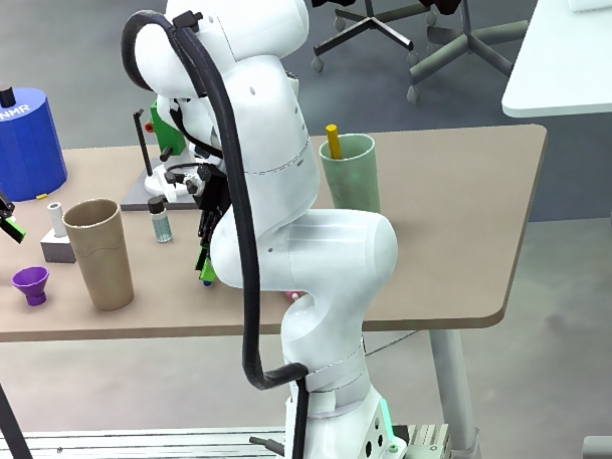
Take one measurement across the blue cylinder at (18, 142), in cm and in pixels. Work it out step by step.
True size ≈ 20.8 cm
Endpoints: (2, 85), (35, 198)
Apparent size = sqrt((35 - 2)^2 + (198 - 85)^2) = 118 px
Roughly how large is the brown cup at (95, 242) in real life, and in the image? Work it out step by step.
True size ≈ 17.6 cm
Endpoints: (88, 200), (108, 311)
Apparent size = sqrt((108 - 88)^2 + (311 - 200)^2) = 113 px
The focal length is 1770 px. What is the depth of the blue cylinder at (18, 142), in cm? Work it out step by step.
Depth = focal length * true size / apparent size = 1770 * 20.8 / 118 = 312.0 cm
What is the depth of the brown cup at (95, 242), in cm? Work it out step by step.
Depth = focal length * true size / apparent size = 1770 * 17.6 / 113 = 275.7 cm
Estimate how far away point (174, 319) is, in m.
2.720
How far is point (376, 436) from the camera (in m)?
2.477
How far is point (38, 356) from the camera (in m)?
4.378
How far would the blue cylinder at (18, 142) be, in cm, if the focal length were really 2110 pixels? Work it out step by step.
Depth = focal length * true size / apparent size = 2110 * 20.8 / 118 = 371.9 cm
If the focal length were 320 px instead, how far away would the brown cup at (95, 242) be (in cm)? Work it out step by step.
Depth = focal length * true size / apparent size = 320 * 17.6 / 113 = 49.8 cm
